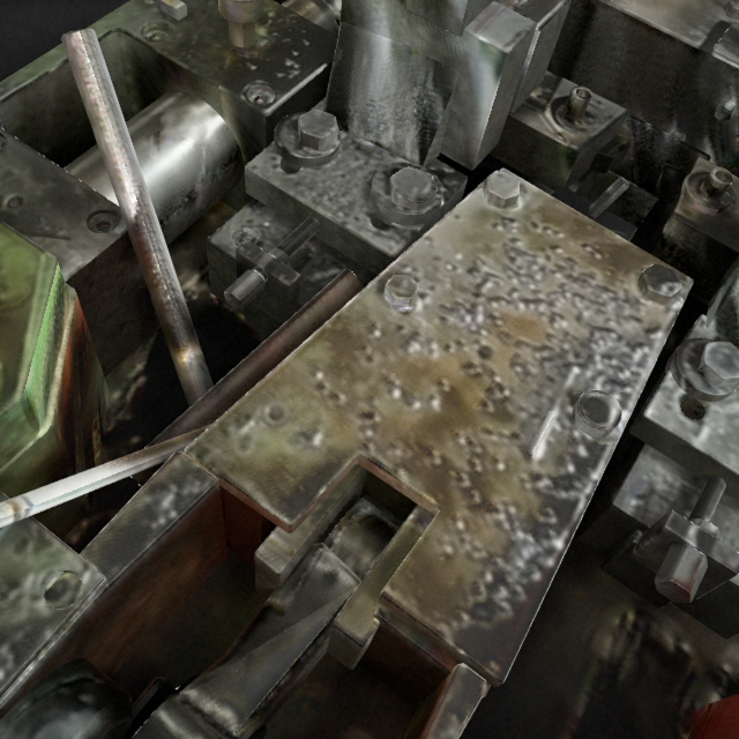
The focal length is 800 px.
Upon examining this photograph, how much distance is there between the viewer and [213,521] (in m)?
0.38

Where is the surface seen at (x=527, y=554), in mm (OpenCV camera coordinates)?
(69, 81, 349)

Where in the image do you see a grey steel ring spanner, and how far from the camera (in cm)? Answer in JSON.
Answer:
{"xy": [126, 468], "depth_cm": 37.2}

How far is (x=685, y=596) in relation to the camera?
0.38 meters

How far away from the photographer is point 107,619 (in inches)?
13.66

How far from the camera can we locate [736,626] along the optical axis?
0.44 meters

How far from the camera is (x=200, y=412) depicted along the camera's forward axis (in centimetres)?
43.5

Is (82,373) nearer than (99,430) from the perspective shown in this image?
Yes

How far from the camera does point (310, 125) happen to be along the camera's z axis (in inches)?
18.86

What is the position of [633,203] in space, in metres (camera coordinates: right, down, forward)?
(0.199, -0.125, 0.601)

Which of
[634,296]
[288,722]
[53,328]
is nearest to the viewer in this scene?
[53,328]

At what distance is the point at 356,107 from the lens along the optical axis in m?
0.49

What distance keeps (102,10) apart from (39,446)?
1.556ft

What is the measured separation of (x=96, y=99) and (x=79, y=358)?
0.13 metres

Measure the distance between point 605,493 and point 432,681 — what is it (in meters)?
0.17

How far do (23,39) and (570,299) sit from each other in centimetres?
48.7

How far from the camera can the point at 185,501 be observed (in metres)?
0.35

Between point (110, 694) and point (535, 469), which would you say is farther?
point (535, 469)

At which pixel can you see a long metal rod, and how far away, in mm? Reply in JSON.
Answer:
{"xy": [159, 288], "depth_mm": 424}
